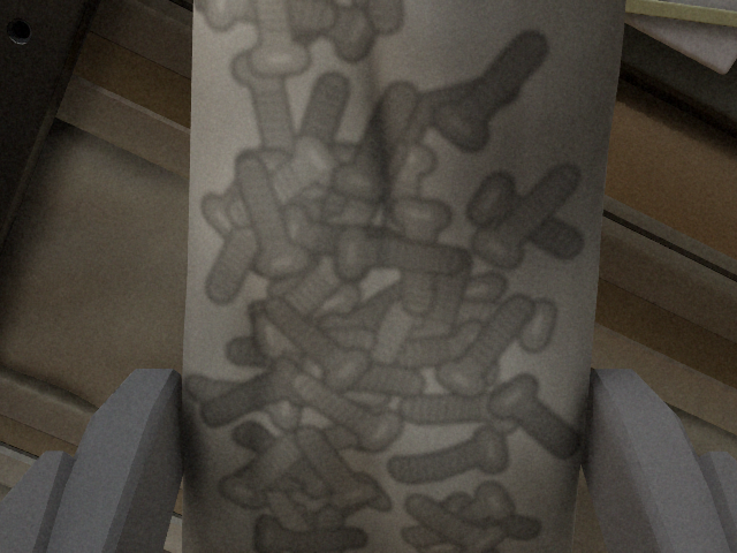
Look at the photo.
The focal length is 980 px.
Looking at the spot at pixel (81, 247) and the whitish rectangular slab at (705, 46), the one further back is the whitish rectangular slab at (705, 46).
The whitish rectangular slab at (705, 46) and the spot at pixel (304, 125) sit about 0.47 m from each other.
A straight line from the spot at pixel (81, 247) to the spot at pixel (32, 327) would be 0.03 m long.
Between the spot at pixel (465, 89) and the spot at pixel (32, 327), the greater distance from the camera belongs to the spot at pixel (32, 327).
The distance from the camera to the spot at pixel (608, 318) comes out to 0.28 m.
